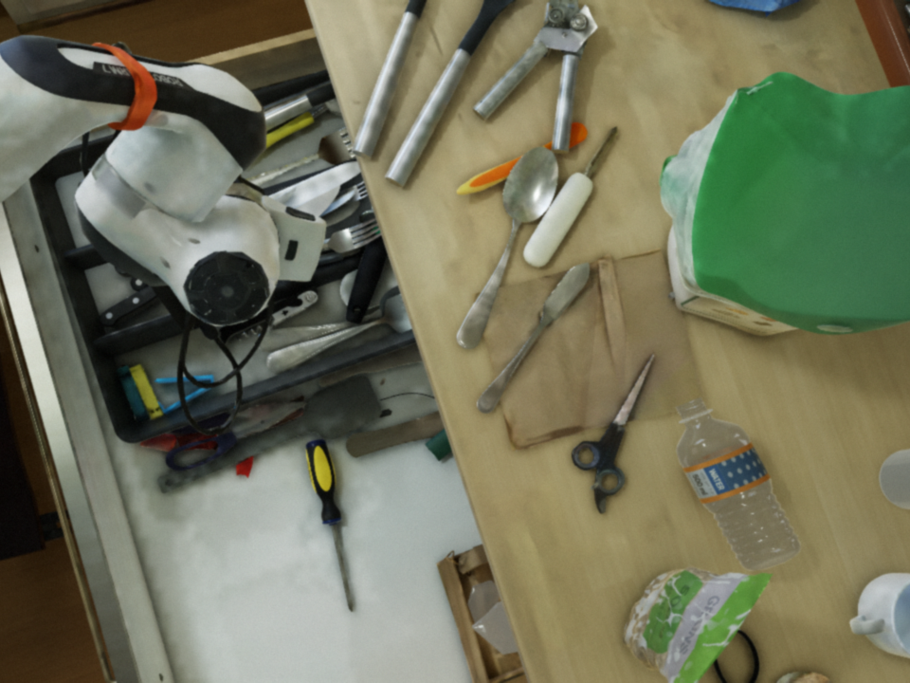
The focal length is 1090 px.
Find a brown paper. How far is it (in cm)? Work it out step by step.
Position in the image: (577, 380)
Edges: (519, 362), (684, 322)
Span in the image = √((684 - 519)² + (362 - 322)²) = 170 px
Physical span ≈ 18.1 cm
Depth = focal length · physical span / span in the image = 1090 · 18.1 / 170 = 116.1 cm
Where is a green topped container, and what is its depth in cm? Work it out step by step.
Position in the image: (814, 208)
Edges: (822, 88), (825, 333)
Span in the image = √((825 - 822)² + (333 - 88)²) = 245 px
Physical span ≈ 21.8 cm
Depth = focal length · physical span / span in the image = 1090 · 21.8 / 245 = 97.0 cm
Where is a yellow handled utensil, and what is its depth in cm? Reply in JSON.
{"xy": [302, 122], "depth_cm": 130.1}
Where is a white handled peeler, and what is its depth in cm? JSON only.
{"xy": [571, 192], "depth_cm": 114.2}
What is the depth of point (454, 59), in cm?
113.7
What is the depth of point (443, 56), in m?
1.17
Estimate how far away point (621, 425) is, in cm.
112.2
